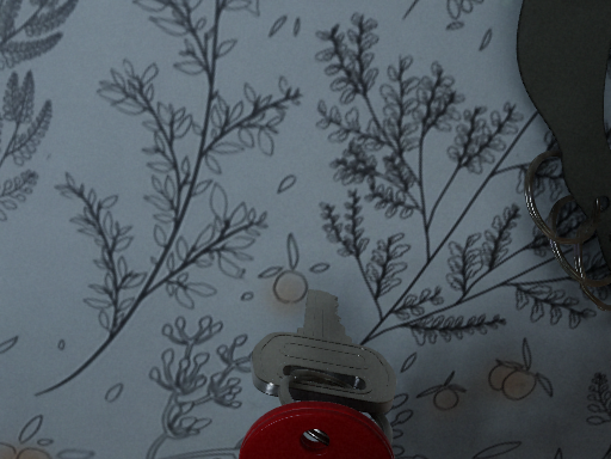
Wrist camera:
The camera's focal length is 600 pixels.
[request] Using depth, how far is the grey oval ring at x=575, y=102 from the key at x=303, y=355, in centimetres? Number only.
[reply] 8.9
[request] Looking at this photo, what's the depth of the grey oval ring at x=575, y=102, in centimetres? Number only.
[reply] 13.9
[request] Check: the key at x=303, y=355 nearer than 7 centimeters to camera?
[reply] no
[request] Camera distance of the spot at pixel x=273, y=30, in centimetres? Number only.
[reply] 14.0
[request] Does the spot at pixel x=202, y=85 lie farther from the camera than the spot at pixel x=591, y=458?
[reply] no
